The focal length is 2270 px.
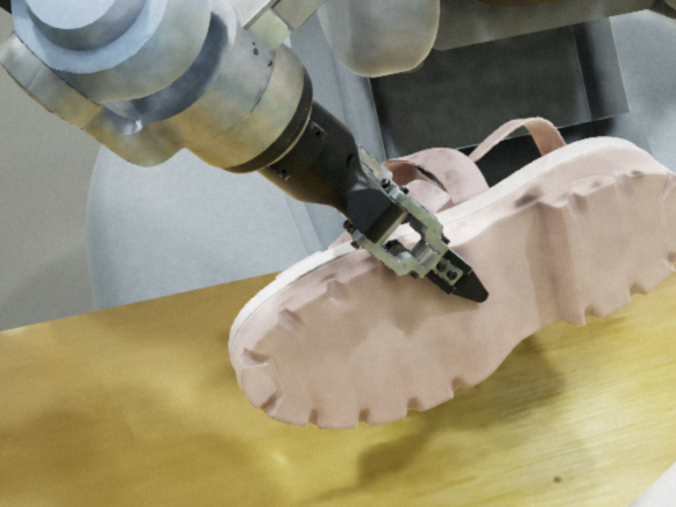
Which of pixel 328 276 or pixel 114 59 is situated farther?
pixel 328 276

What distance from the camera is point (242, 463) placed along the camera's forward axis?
1.390 m

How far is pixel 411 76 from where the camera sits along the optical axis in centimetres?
161.0

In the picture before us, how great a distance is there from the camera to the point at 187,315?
1.477m

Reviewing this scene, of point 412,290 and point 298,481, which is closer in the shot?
point 412,290

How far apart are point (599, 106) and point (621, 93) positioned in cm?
1.8

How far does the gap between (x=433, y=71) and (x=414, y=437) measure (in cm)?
32.2

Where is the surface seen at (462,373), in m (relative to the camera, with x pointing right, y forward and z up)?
(0.073, 1.323, -0.070)

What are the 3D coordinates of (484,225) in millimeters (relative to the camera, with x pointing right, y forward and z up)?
(83, 1286, 16)

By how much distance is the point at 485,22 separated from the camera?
143.8cm

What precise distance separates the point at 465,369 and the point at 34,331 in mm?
308

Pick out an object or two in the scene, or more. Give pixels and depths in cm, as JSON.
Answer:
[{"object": "pink platform sandal", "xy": [582, 242], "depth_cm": 130.6}]

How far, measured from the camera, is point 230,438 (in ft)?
4.606

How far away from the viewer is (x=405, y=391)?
1.312 meters

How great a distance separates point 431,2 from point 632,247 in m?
0.190

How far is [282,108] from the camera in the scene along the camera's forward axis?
1153 mm

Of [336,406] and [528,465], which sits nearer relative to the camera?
[336,406]

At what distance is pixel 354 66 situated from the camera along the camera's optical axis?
1400 mm
